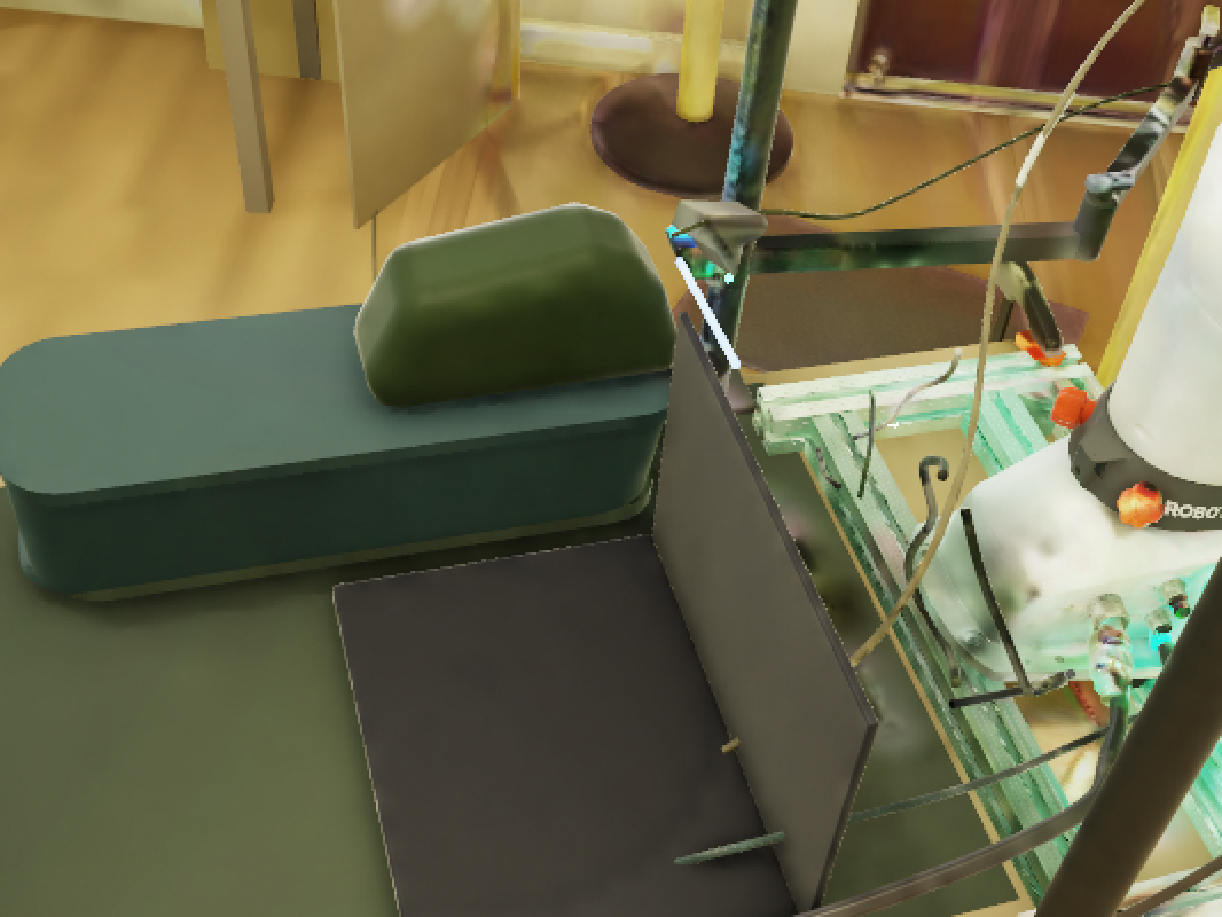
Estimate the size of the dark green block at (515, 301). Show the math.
True size: about 19.9 cm
Edges: (355, 324), (662, 280)
Size in the image = sqrt((662 - 355)^2 + (324 - 280)^2) = 310 px
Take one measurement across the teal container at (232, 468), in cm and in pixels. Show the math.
True size: about 17.5 cm
Edges: (321, 307), (350, 563)
Size in the image = sqrt((350 - 321)^2 + (563 - 307)^2) = 258 px
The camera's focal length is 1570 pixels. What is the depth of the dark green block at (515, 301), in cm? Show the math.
Depth = focal length * true size / size in the image = 1570 * 19.9 / 310 = 100.8 cm
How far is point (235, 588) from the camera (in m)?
1.06
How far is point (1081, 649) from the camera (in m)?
1.03
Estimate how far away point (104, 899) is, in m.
0.90
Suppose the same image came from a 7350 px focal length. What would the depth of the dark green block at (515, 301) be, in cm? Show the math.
Depth = focal length * true size / size in the image = 7350 * 19.9 / 310 = 471.8 cm
